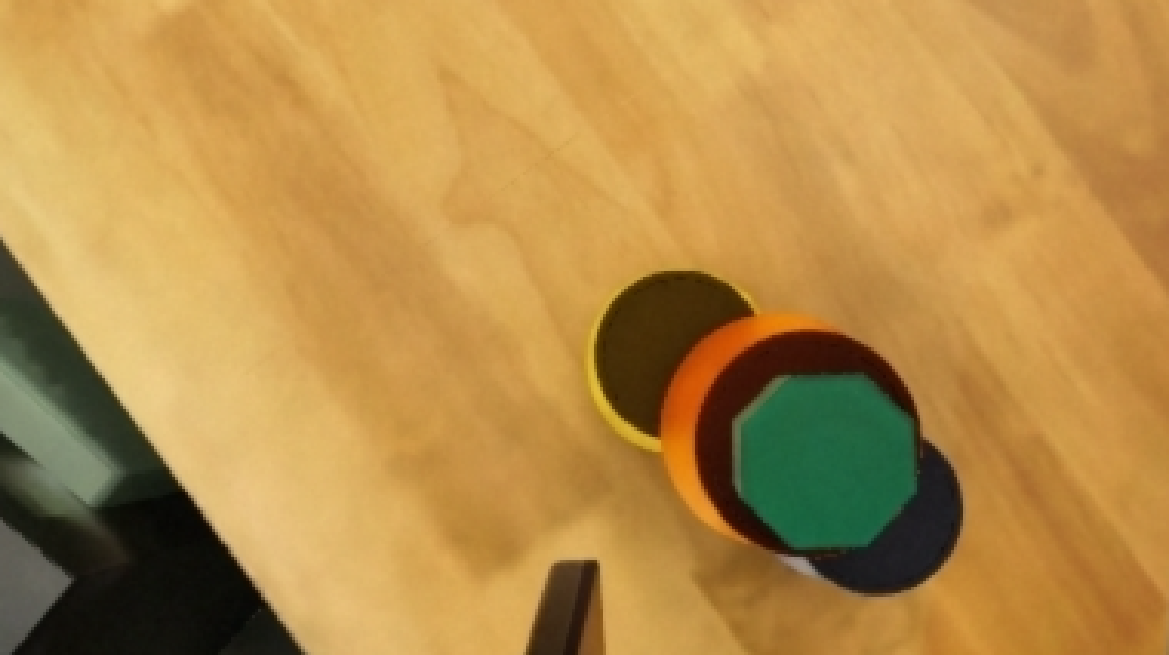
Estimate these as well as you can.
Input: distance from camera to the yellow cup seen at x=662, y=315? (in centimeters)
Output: 34.3 cm
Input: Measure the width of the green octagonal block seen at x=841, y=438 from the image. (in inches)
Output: 1.6 in
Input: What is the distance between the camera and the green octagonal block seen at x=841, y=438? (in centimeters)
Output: 22.1 cm
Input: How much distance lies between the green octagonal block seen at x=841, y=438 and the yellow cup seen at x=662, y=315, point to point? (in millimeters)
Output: 134 mm
